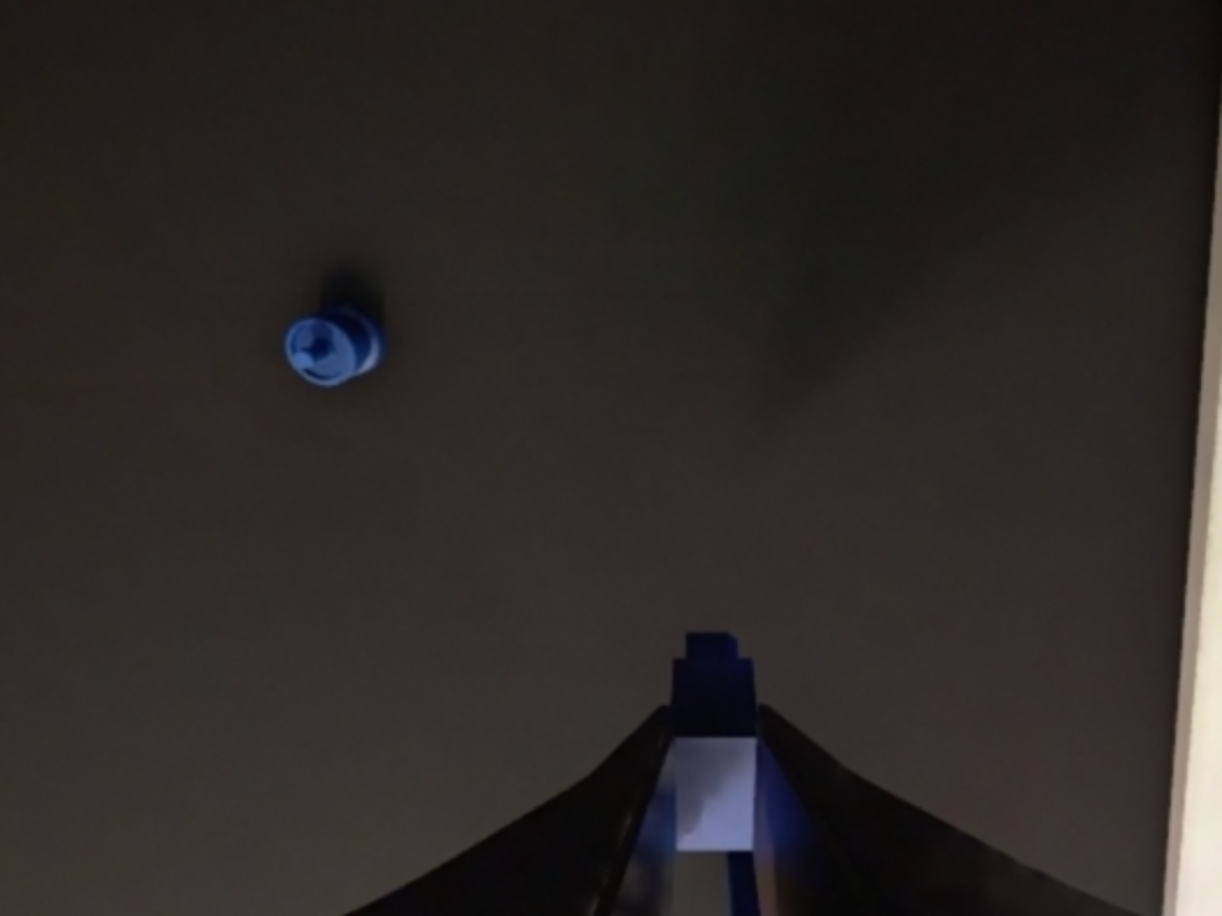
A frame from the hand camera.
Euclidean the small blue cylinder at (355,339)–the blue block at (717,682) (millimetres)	99
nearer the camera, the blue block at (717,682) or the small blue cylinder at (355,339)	blue block
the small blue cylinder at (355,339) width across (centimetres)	1.3
